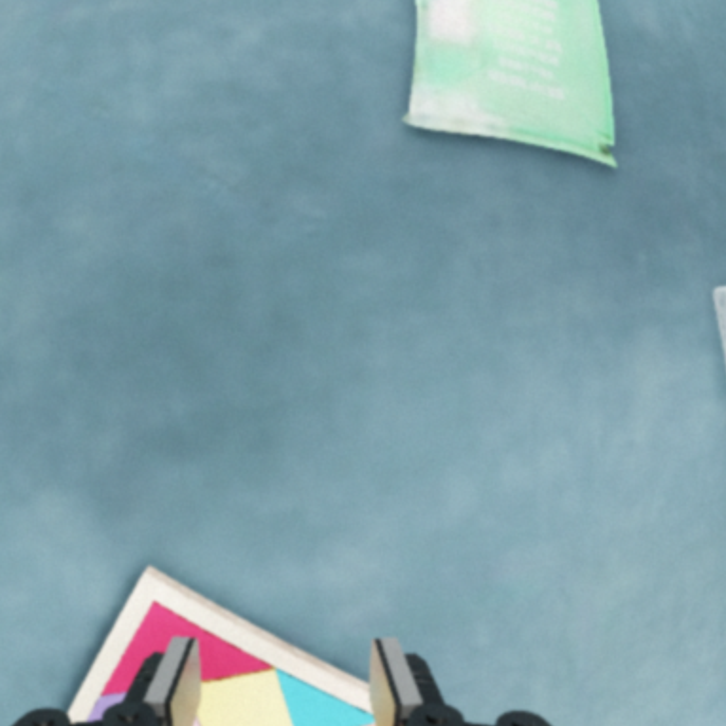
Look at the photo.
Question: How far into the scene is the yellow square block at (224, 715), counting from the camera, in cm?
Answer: 18

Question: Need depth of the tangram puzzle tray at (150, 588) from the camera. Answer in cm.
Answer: 17

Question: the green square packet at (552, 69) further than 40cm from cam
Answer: No

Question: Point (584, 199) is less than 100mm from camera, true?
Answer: No

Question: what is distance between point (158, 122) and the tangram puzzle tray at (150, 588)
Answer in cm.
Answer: 17

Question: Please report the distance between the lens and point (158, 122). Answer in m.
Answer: 0.18

